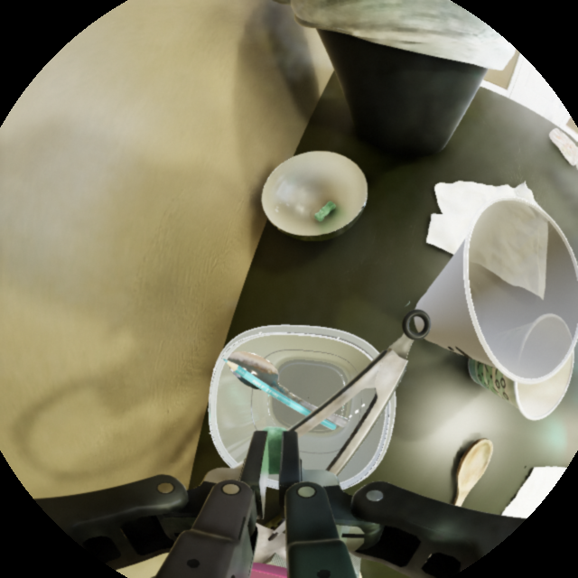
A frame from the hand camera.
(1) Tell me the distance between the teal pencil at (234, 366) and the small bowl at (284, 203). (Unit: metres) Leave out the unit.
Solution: 0.211
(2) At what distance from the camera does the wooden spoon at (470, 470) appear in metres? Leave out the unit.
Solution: 0.156
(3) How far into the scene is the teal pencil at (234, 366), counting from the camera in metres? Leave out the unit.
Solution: 0.192
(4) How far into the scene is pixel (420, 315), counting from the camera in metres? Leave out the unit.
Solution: 0.149
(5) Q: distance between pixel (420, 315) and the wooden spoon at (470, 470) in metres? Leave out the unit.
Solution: 0.253
